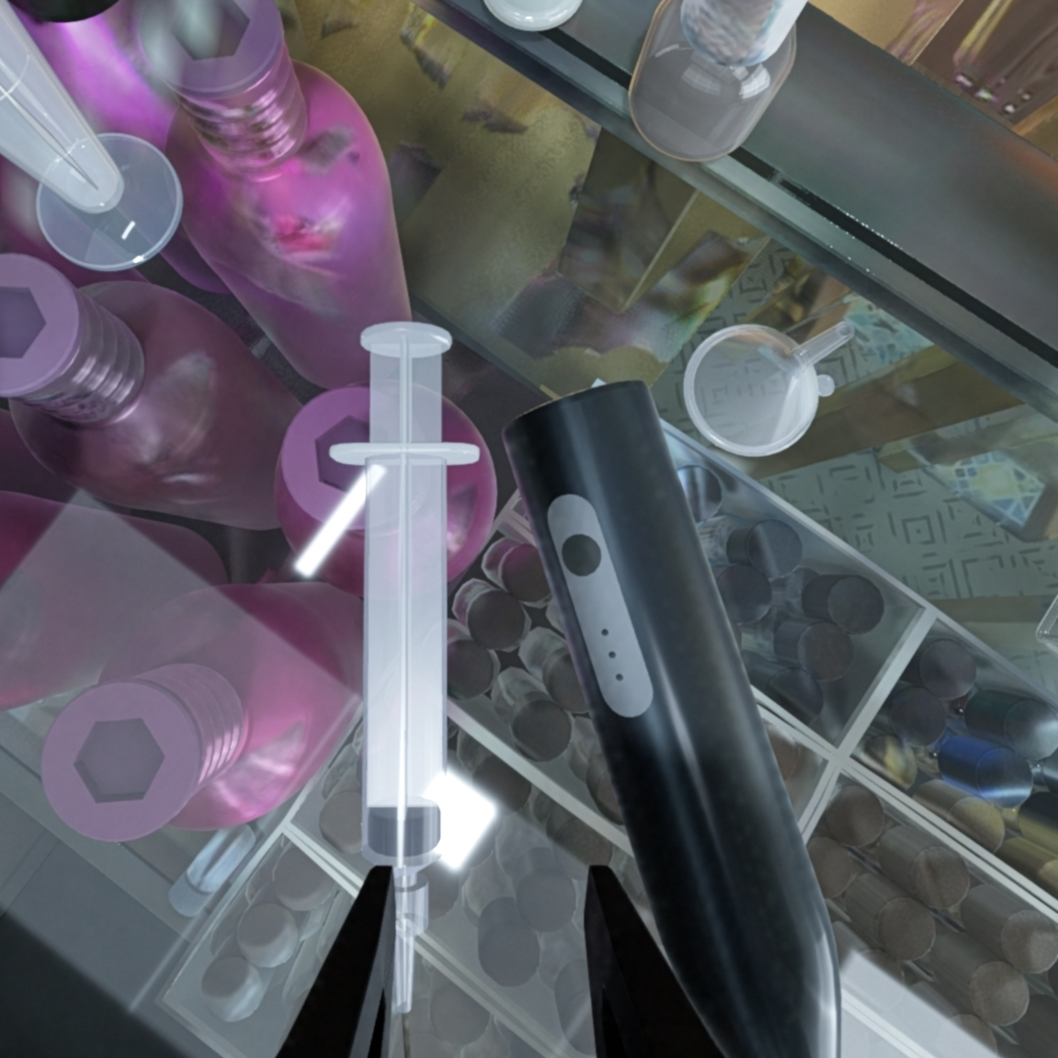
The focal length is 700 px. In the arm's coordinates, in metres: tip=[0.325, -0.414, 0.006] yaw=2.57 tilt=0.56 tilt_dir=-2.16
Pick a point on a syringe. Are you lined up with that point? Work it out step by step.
Syringe: pixel (405, 407)
Going straight down, the gripper lands at: (484, 812)
Error right in the picture ≈ -0.016 m
Error up in the picture ≈ 0.082 m
Picture right, in the arm's axes = (cos(yaw), sin(yaw)) = (cos(2.57), sin(2.57)) = (-0.841, 0.541)
Picture up, in the arm's axes = (-sin(yaw), cos(yaw)) = (-0.541, -0.841)
Move = error right × picture right + error up × picture up = -0.016 × (-0.841, 0.541) + 0.082 × (-0.541, -0.841) = (-0.031, -0.078) m
New position = tip + move = (0.325, -0.414) + (-0.031, -0.078) = (0.294, -0.492) m
Distance to move = √((-0.031)² + (-0.078)²) = 0.084 m
Lined up (within 0.02 m)? 0.084 ≥ 0.02, so no
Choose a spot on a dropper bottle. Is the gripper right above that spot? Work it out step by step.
Dropper bottle: pixel (723, 109)
Going straight down, the gripper lands at: (484, 812)
Error right in the picture ≈ 0.048 m
Error up in the picture ≈ 0.143 m
Picture right, in the arm's axes = (cos(yaw), sin(yaw)) = (cos(2.57), sin(2.57)) = (-0.841, 0.541)
Picture up, in the arm's axes = (-sin(yaw), cos(yaw)) = (-0.541, -0.841)
Move = error right × picture right + error up × picture up = 0.048 × (-0.841, 0.541) + 0.143 × (-0.541, -0.841) = (-0.118, -0.094) m
New position = tip + move = (0.325, -0.414) + (-0.118, -0.094) = (0.207, -0.508) m
Distance to move = √((-0.118)² + (-0.094)²) = 0.151 m
Lined up (within 0.02 m)? 0.151 ≥ 0.02, so no
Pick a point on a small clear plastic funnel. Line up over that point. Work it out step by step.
Small clear plastic funnel: pixel (727, 390)
Going straight down, the gripper lands at: (484, 812)
Error right in the picture ≈ 0.051 m
Error up in the picture ≈ 0.087 m
Picture right, in the arm's axes = (cos(yaw), sin(yaw)) = (cos(2.57), sin(2.57)) = (-0.841, 0.541)
Picture up, in the arm's axes = (-sin(yaw), cos(yaw)) = (-0.541, -0.841)
Move = error right × picture right + error up × picture up = 0.051 × (-0.841, 0.541) + 0.087 × (-0.541, -0.841) = (-0.090, -0.046) m
New position = tip + move = (0.325, -0.414) + (-0.090, -0.046) = (0.235, -0.460) m
Distance to move = √((-0.090)² + (-0.046)²) = 0.101 m
Lined up already (within 0.02 m)? 0.101 ≥ 0.02, so no
